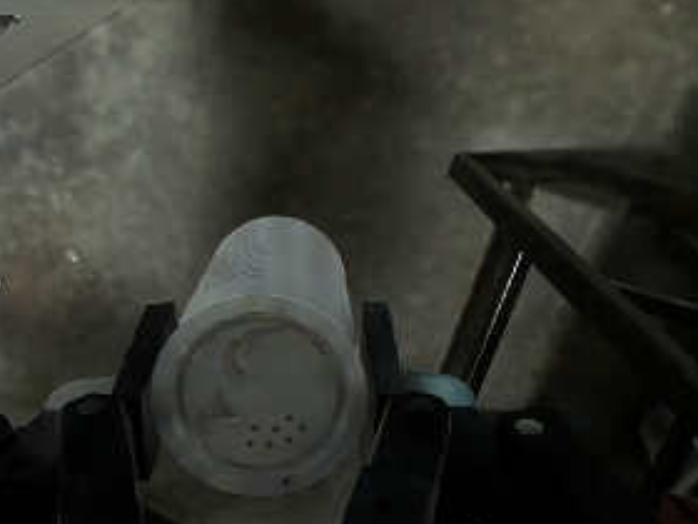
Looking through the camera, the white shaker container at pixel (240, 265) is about 178mm away.
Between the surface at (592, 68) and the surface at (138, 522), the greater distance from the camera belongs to the surface at (592, 68).
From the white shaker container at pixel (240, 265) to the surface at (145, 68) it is 964mm.
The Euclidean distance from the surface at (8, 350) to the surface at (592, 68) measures 931mm.
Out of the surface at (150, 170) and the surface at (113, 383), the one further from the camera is the surface at (150, 170).
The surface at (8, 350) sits 1170mm from the camera.
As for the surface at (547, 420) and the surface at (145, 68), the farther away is the surface at (145, 68).
